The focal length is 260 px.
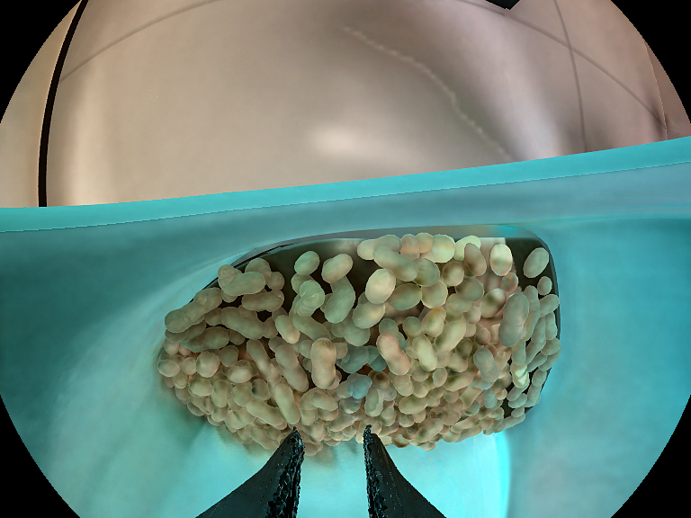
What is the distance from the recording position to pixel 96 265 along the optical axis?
19 mm

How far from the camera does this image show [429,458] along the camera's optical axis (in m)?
0.182

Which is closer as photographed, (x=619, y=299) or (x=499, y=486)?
(x=619, y=299)

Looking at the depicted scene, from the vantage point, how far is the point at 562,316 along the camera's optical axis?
0.179m

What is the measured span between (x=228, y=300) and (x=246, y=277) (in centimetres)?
2.6

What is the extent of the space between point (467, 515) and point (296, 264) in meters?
0.262

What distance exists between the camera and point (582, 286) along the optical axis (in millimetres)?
134

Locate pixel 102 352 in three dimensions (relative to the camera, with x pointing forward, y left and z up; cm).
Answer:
(6.7, 10.1, -3.9)

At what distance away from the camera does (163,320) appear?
0.148 metres

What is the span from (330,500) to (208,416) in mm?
138

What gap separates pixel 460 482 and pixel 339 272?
227 millimetres

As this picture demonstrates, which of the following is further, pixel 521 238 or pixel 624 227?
pixel 521 238

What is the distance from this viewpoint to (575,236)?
0.395ft

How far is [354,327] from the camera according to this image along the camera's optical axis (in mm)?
143

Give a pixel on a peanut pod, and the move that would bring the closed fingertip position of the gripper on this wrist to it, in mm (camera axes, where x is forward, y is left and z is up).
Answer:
(508,337), offset (30, -105, 36)

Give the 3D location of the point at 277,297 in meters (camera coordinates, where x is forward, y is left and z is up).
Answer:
(0.161, 0.044, -0.025)

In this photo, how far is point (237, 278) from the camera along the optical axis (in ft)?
0.469
